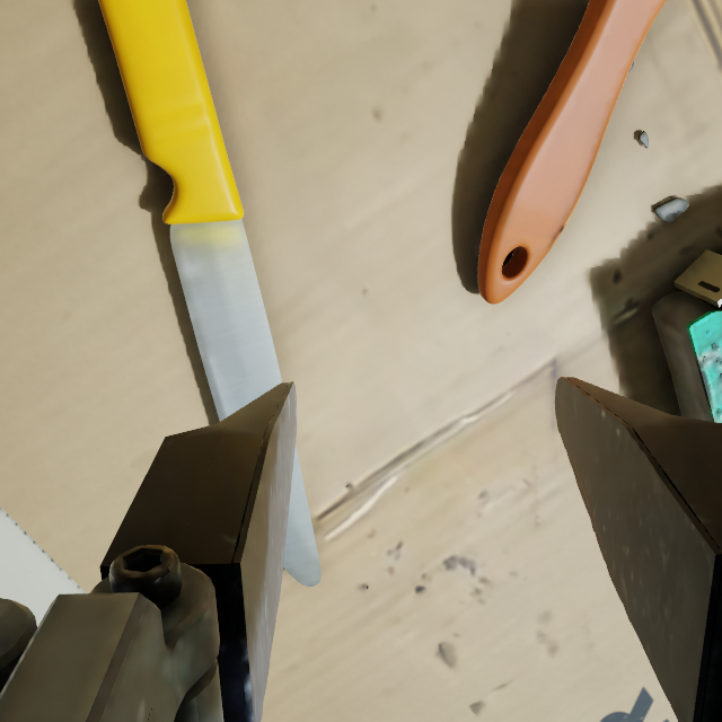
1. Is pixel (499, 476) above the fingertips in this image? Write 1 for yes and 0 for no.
0
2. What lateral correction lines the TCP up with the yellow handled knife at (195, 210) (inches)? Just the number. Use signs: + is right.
-2.1
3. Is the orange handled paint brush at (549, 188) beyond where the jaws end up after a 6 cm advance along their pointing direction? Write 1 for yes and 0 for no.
1
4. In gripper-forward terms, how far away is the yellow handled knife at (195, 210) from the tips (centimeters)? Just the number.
10.7
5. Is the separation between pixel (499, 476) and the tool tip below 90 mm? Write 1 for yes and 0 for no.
0
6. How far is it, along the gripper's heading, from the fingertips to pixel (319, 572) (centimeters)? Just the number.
12.0
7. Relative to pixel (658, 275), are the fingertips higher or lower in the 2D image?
lower
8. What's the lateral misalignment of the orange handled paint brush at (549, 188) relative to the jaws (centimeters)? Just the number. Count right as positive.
+4.4
